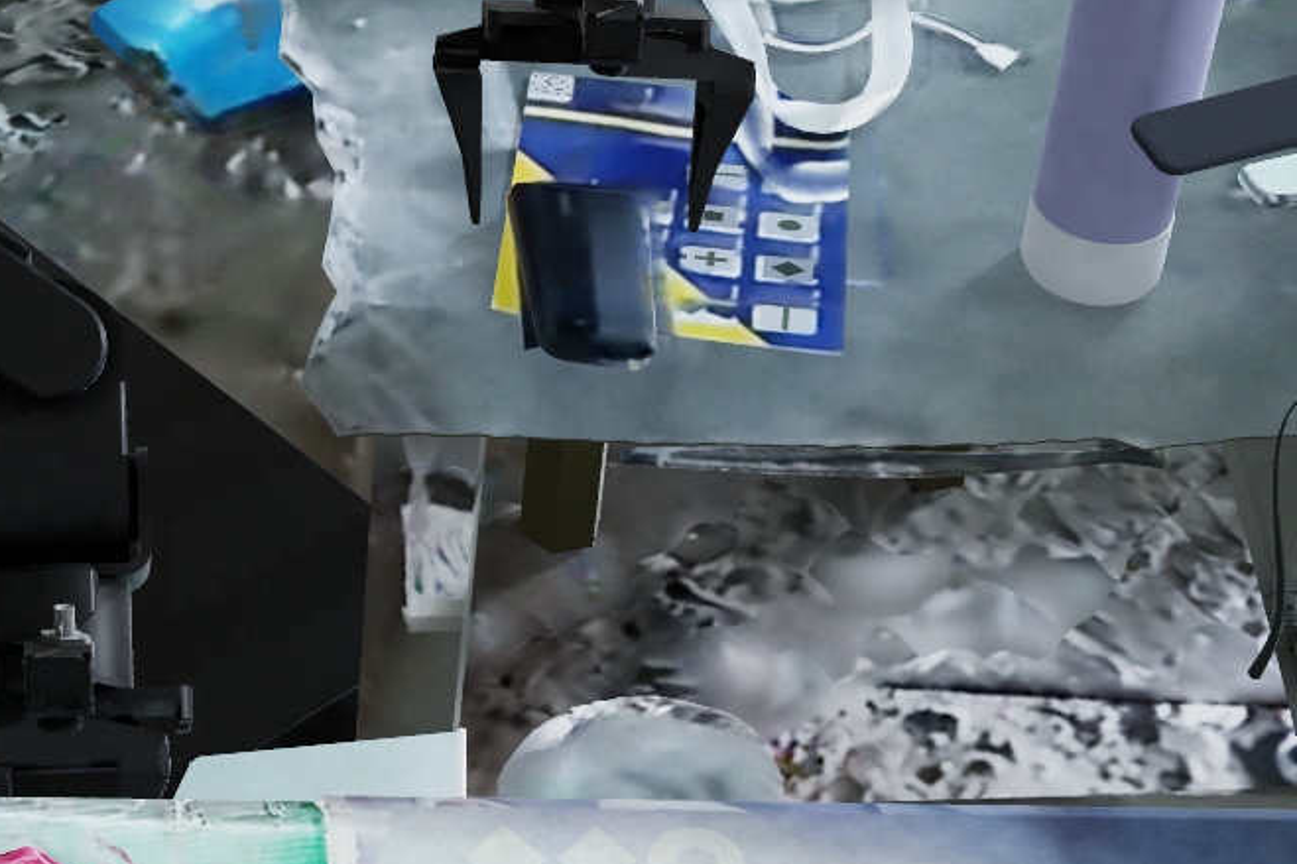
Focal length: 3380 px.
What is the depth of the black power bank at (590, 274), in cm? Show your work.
Physical size ~ 6.3 cm
Edge pixels: (517, 279), (651, 271)
Size in the image = sqrt((651 - 517)**2 + (279 - 271)**2) = 134 px
Depth = focal length * physical size / size in the image = 3380 * 6.3 / 134 = 158.9 cm
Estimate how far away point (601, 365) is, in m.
1.555
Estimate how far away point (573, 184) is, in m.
1.669
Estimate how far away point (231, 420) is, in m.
2.023
